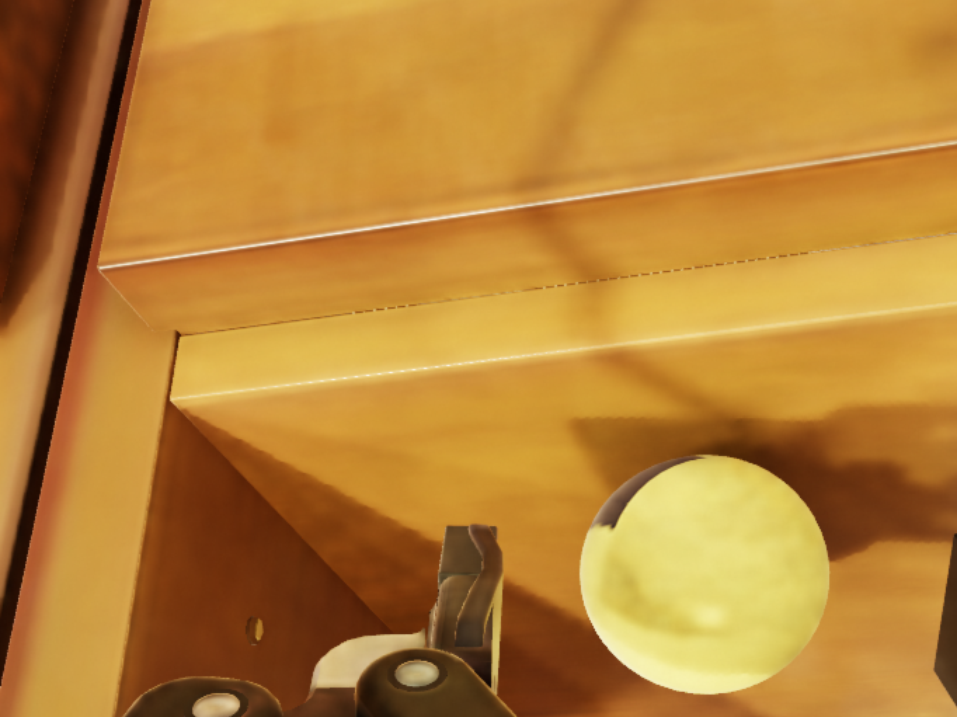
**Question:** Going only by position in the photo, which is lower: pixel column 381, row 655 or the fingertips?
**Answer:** pixel column 381, row 655

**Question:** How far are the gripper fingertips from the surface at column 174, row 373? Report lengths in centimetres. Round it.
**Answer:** around 9 centimetres

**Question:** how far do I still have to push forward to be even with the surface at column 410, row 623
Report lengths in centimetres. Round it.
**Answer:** around 9 centimetres

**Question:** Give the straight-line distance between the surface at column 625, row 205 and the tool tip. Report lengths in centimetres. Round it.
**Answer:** around 5 centimetres

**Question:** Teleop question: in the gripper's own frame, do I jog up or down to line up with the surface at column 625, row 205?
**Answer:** up

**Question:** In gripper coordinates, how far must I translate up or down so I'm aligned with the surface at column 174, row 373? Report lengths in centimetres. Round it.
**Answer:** up: 2 centimetres

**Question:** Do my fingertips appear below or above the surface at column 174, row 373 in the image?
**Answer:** below

